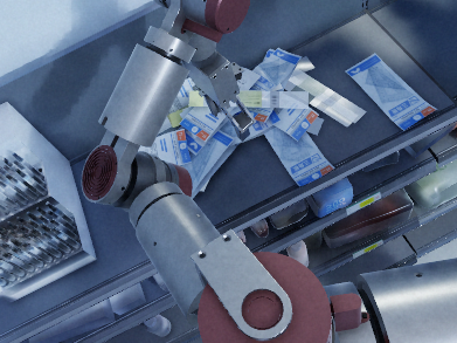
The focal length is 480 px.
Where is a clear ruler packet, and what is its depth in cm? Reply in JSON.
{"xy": [329, 96], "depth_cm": 100.4}
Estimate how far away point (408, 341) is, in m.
0.337
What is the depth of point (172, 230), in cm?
52.4
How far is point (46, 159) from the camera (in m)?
0.943
